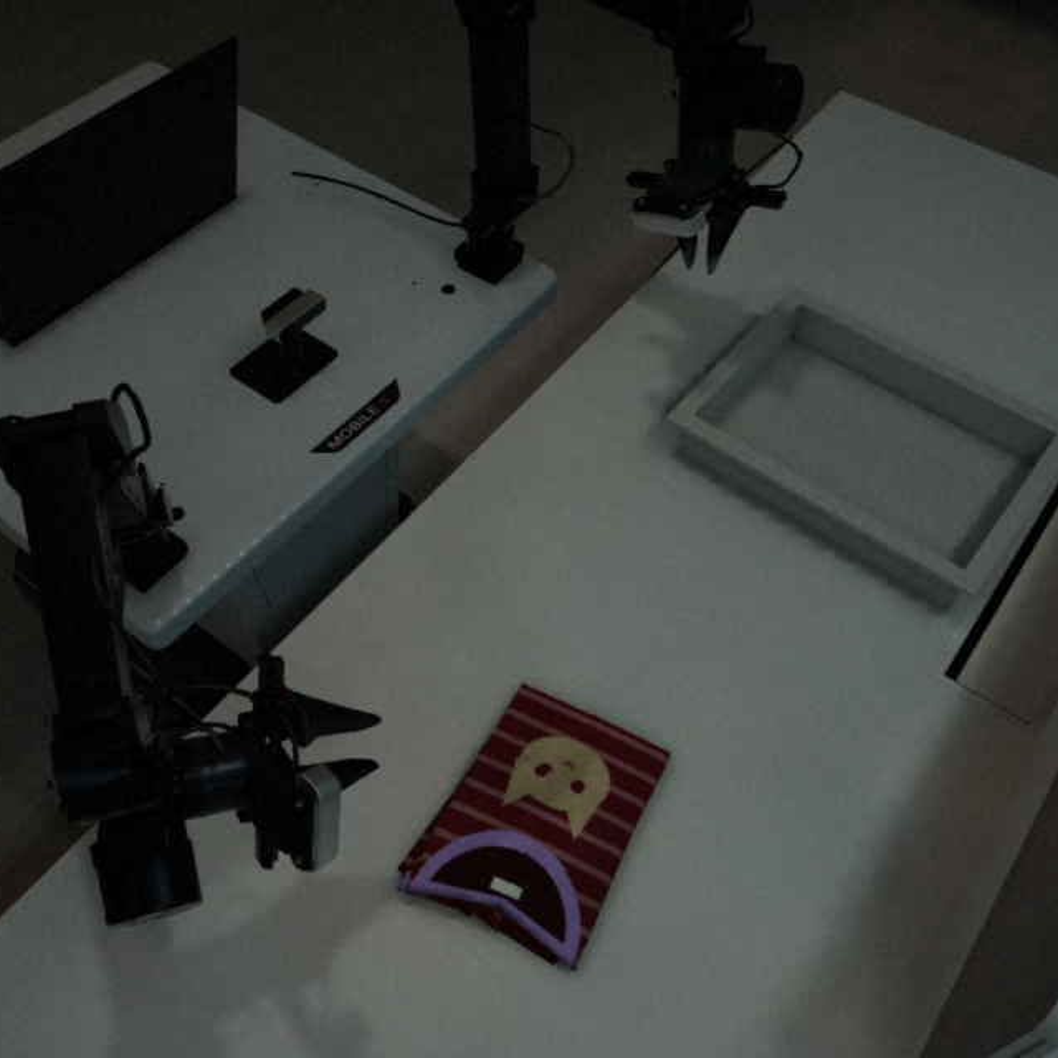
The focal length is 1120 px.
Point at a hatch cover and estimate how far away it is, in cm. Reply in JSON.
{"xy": [1032, 665], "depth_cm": 115.1}
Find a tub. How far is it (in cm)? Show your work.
Pixel: (832, 465)
Opposite edges: (728, 353), (1021, 526)
Apparent size = √((1021 - 728)² + (526 - 353)²) = 340 px
Real size ≈ 37.1 cm
Distance from the camera = focal length · real size / apparent size = 1120 · 37.1 / 340 = 122.2 cm
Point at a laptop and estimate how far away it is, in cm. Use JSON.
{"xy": [103, 209], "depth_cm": 133.8}
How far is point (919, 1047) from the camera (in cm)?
93.1
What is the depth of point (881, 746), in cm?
109.3
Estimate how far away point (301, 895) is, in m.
0.99
